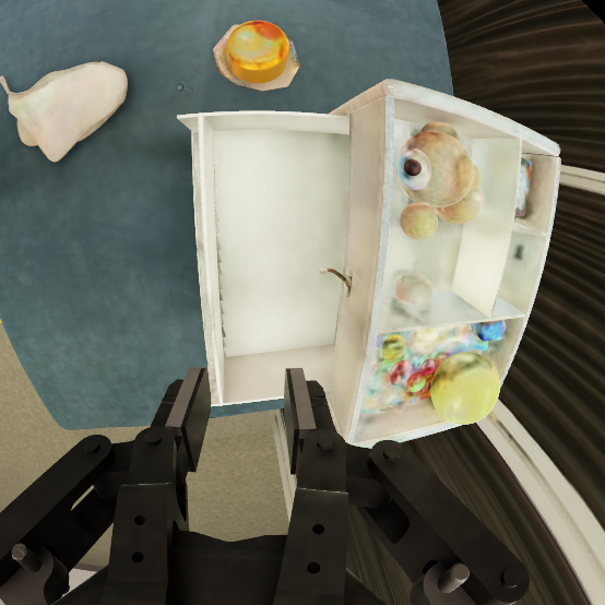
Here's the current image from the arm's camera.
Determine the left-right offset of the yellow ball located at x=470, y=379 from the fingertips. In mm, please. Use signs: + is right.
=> 129
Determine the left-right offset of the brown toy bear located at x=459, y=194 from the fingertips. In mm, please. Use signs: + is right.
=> 102
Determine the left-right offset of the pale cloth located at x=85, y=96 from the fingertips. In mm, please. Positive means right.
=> -187
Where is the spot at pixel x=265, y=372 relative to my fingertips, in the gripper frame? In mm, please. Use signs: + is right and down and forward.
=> [8, 65, 113]
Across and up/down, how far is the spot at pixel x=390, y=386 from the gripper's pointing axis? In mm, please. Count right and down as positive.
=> [93, 46]
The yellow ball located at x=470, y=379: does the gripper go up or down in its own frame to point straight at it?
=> down
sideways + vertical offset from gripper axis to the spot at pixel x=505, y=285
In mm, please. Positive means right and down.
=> [176, -28]
